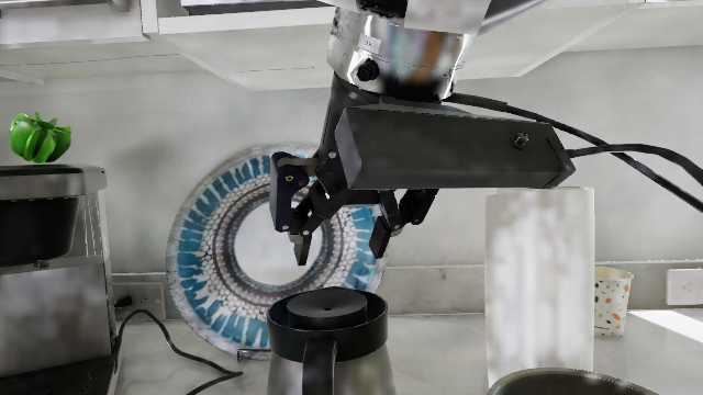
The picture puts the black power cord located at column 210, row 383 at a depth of 546 millimetres.
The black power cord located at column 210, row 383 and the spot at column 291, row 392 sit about 220 millimetres from each other.
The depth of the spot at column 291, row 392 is 387 millimetres.
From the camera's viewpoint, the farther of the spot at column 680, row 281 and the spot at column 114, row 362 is the spot at column 680, row 281.
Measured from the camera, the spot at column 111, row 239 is 894 millimetres away.
